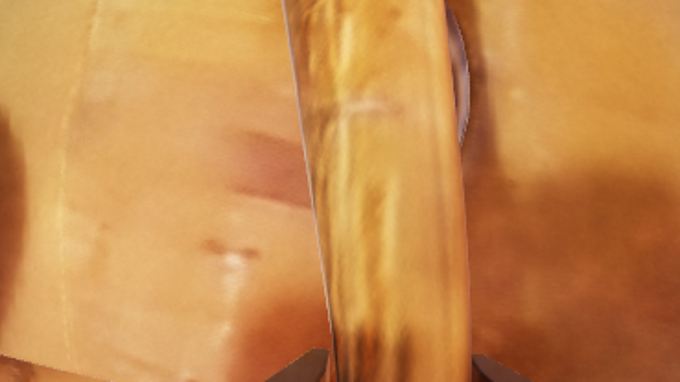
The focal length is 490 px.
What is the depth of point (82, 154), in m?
0.160
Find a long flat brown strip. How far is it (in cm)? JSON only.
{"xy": [386, 100], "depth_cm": 10.0}
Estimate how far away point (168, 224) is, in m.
0.154
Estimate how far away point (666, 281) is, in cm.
15.8
